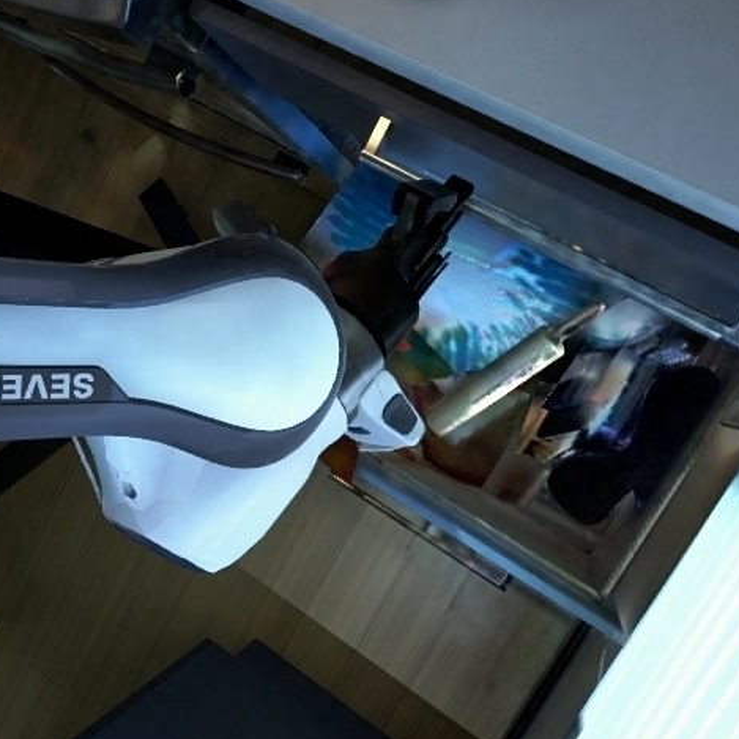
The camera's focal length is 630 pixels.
What's the range from the camera to the point at x=260, y=523 (mm)?
359 mm
What's the range from the camera to the point at x=106, y=698 (mm)?
1571 mm
What's the range from the camera to the point at x=557, y=476 (mm)?
1060 mm
What's the range from the camera to the point at x=654, y=418 (mm)?
993 mm
What's the range from the camera to the point at x=328, y=377 (mm)?
268 mm
What's the range from the camera to the point at x=538, y=317 (mm)?
1014 mm
Less than 200 mm between the lens and the point at x=131, y=533? Yes or no?
No
